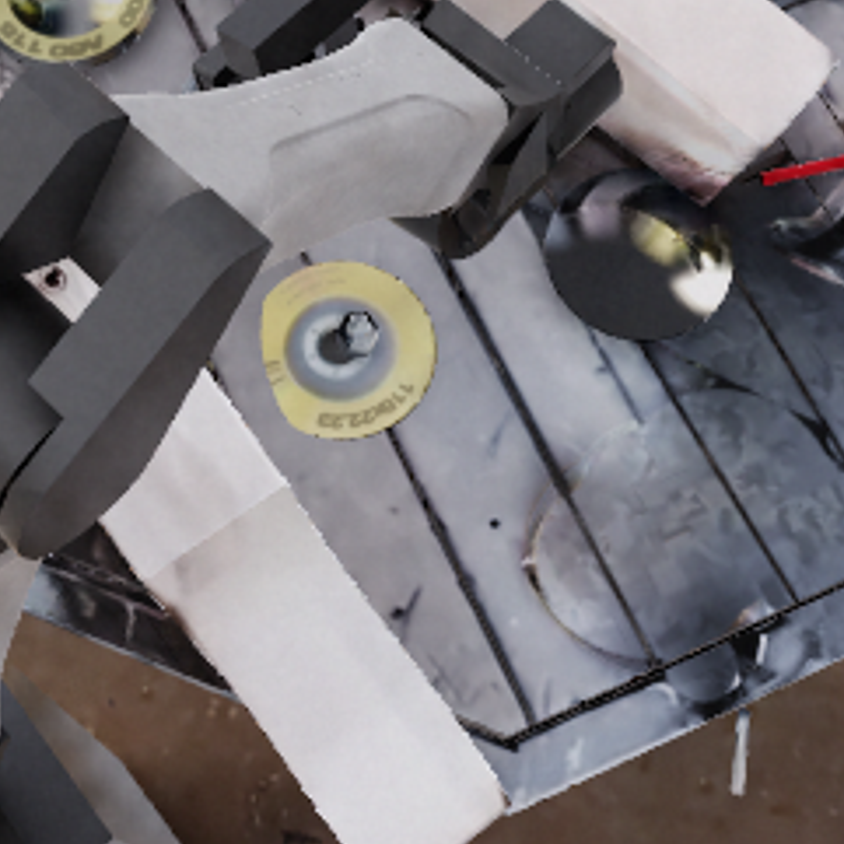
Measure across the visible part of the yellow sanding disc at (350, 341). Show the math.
Actual size ≈ 10.1 cm
Edge pixels: (350, 263), (350, 440)
Size in pixels = 440 − 263 = 177 px
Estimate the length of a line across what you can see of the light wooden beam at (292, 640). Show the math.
Actual size ≈ 7.1 cm
Edge pixels: (228, 686), (360, 592)
Size in pixels = √((360 − 228)² + (686 − 592)²) = 162 px
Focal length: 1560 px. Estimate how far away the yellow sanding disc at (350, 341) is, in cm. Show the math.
Depth = focal length × actual size ÷ size in pixels = 1560 × 10.1 ÷ 177 = 89.0 cm
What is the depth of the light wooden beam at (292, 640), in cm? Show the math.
Depth = focal length × actual size ÷ size in pixels = 1560 × 7.1 ÷ 162 = 68.4 cm
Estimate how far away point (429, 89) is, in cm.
57.4
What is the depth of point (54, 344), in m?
0.470
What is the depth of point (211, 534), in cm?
66.1
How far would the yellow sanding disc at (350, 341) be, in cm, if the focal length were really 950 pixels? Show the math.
Depth = focal length × actual size ÷ size in pixels = 950 × 10.1 ÷ 177 = 54.2 cm
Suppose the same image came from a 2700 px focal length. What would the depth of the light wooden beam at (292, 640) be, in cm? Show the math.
Depth = focal length × actual size ÷ size in pixels = 2700 × 7.1 ÷ 162 = 118.3 cm
